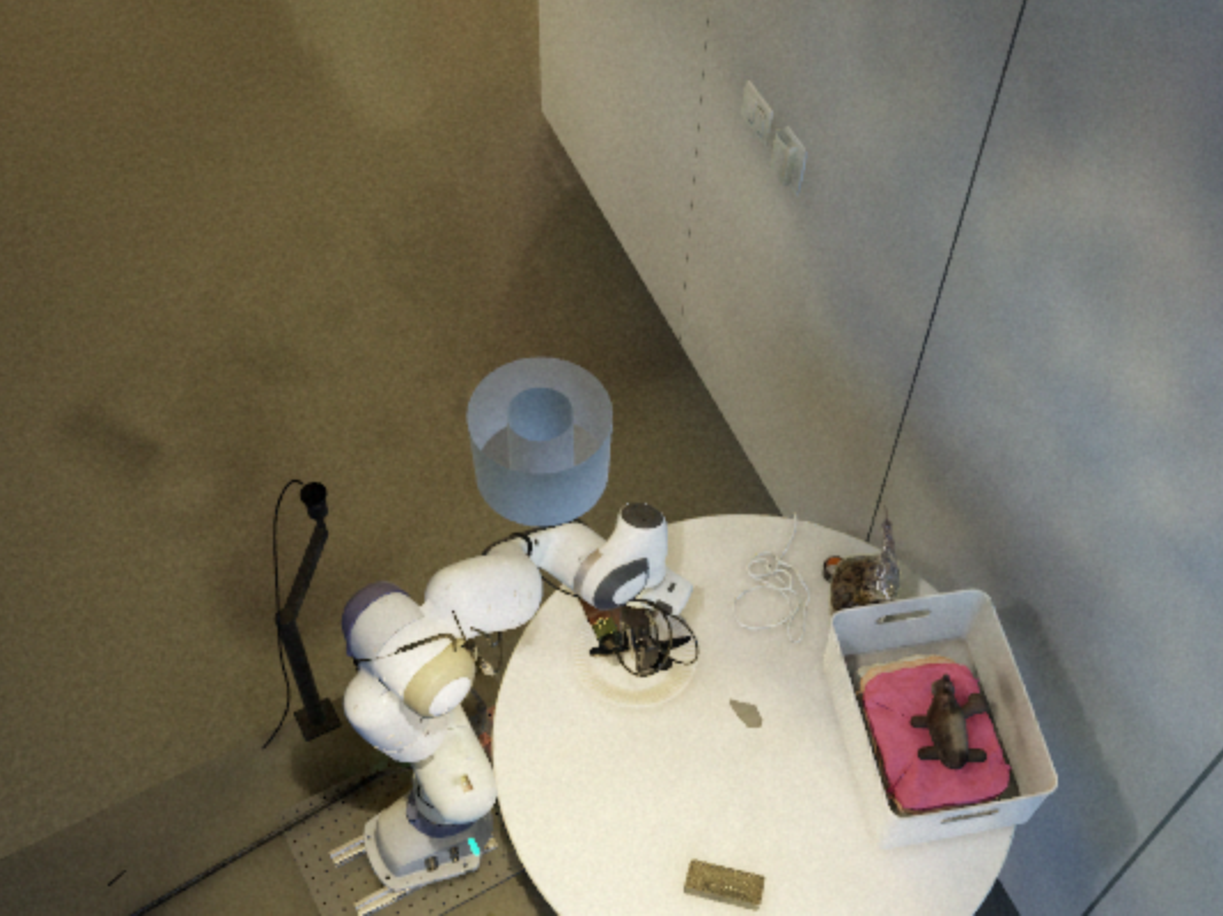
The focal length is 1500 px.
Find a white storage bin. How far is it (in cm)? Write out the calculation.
Location: (985, 653)
Endpoints: (904, 599), (972, 832)
Apparent size = √((972 − 904)² + (832 − 599)²) = 243 px
Real size ≈ 40.6 cm
Distance = focal length × real size / apparent size = 1500 × 40.6 / 243 = 250.6 cm
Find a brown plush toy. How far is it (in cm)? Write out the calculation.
Location: (951, 726)
Endpoints: (947, 672), (947, 766)
Apparent size = 766 − 672 = 94 px
Real size ≈ 15.8 cm
Distance = focal length × real size / apparent size = 1500 × 15.8 / 94 = 252.1 cm
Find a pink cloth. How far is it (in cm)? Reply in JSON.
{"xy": [893, 719], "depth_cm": 253.6}
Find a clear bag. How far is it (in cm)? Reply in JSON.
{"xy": [863, 577], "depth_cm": 260.5}
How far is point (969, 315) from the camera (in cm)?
283.3
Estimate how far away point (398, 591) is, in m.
2.11
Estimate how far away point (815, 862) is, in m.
2.47
